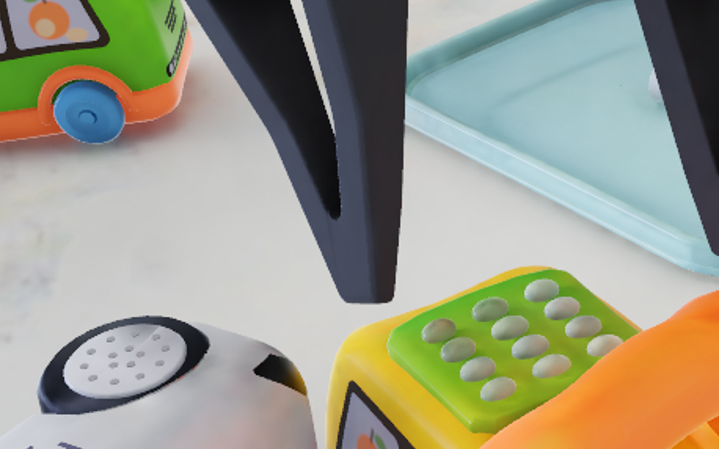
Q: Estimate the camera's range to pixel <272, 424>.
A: Roughly 31.5 cm
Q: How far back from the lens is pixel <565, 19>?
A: Roughly 61.5 cm
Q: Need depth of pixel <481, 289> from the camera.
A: Roughly 34.0 cm
